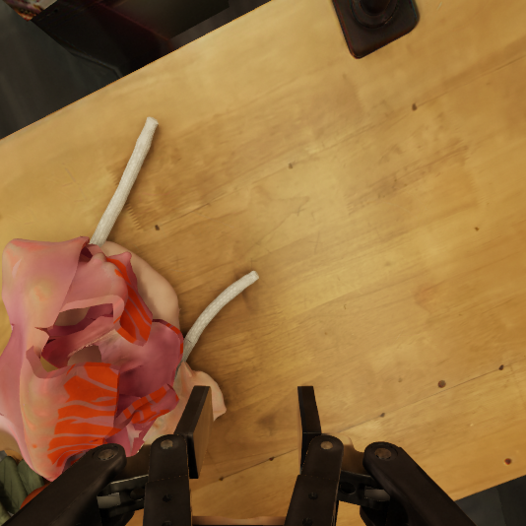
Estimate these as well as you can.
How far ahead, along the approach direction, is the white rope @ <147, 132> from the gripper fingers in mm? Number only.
286

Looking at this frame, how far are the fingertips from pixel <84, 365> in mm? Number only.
176

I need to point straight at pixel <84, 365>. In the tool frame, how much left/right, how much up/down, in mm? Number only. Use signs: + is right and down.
-133, 40

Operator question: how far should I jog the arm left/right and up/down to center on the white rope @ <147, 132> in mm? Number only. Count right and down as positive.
-120, -129

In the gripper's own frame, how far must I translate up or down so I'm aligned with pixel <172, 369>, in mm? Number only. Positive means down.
93

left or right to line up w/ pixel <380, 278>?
right

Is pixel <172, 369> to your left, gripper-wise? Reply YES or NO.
YES

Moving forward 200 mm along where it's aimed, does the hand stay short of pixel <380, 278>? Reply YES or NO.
YES

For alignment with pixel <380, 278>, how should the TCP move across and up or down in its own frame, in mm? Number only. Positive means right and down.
126, 20

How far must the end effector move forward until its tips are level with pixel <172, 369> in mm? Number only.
199

